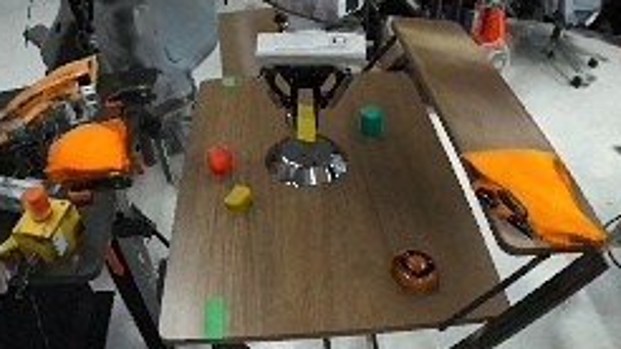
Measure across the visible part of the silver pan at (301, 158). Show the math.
Real size ≈ 11.8 cm
Opposite edges: (275, 142), (335, 178)
Size in the image = √((335 - 275)² + (178 - 142)²) = 70 px
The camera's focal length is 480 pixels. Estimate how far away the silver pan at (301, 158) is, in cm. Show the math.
Distance = focal length · real size / size in the image = 480 · 11.8 / 70 = 80.9 cm
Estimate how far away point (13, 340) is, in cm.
110.1
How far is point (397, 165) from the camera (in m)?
0.785
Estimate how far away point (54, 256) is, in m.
0.619
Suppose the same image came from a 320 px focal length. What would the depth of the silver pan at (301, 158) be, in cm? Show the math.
Distance = focal length · real size / size in the image = 320 · 11.8 / 70 = 53.9 cm
